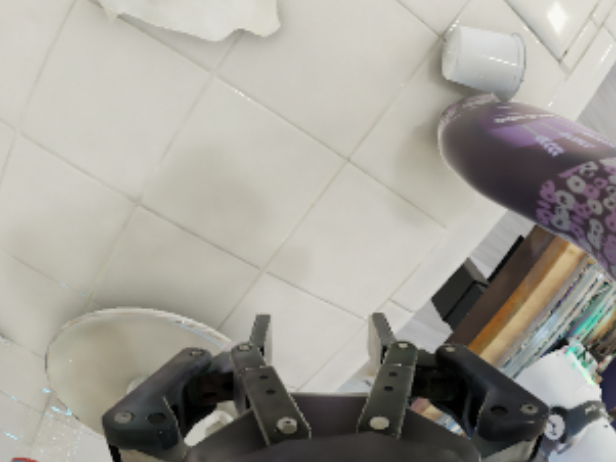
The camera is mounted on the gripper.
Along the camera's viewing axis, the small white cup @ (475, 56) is 227 mm out.
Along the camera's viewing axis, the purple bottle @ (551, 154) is 178 mm out.
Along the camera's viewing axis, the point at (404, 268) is 349 mm out.
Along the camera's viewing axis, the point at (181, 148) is 273 mm out.
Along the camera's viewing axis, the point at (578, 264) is 553 mm out.
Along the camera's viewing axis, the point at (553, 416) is 507 mm out.
